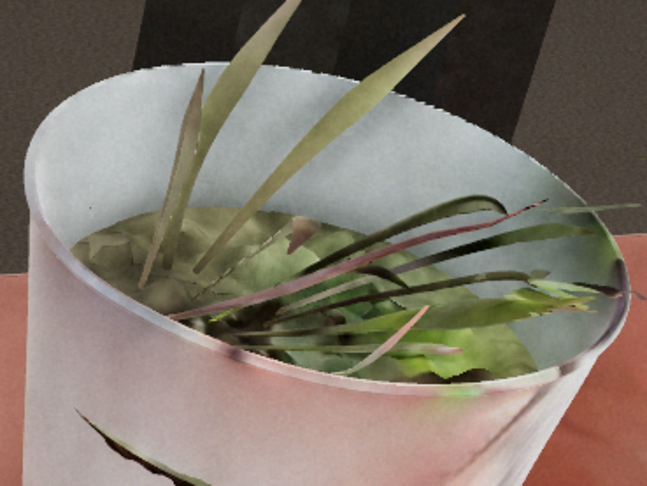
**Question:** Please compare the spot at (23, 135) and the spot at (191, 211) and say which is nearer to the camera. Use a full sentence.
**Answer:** Between the spot at (23, 135) and the spot at (191, 211), the one that comes first in depth is the spot at (191, 211).

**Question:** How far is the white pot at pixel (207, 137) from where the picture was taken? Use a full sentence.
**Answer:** The range from the camera to the white pot at pixel (207, 137) is 422 mm.

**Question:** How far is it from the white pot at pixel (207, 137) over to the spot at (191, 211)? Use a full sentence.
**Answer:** As the crow flies, the white pot at pixel (207, 137) to the spot at (191, 211) is 34 mm.

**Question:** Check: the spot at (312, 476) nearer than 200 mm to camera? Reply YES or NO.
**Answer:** NO

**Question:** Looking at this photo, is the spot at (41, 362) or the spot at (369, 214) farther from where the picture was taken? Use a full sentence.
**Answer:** Between the spot at (41, 362) and the spot at (369, 214), the one lying at greater depth is the spot at (369, 214).

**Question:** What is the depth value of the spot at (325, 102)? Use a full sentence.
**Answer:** The depth of the spot at (325, 102) is 450 mm.

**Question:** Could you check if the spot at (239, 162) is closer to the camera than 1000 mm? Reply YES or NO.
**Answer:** YES

